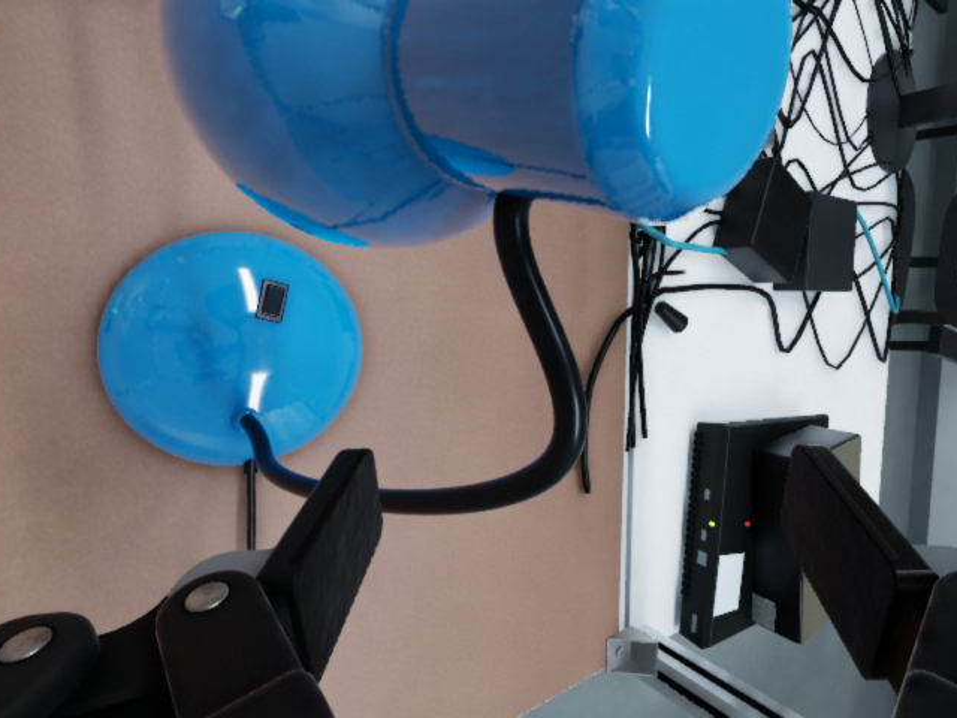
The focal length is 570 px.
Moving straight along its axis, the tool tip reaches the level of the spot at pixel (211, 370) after 7.5 inches.
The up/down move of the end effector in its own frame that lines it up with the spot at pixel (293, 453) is 5.5 inches down.
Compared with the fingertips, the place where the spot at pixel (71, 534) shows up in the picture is lower.
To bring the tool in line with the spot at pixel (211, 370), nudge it left.
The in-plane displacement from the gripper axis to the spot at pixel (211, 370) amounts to 8.1 inches left and 2.5 inches down.
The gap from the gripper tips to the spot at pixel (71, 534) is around 13.7 inches.
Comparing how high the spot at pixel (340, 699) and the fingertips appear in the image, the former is lower.
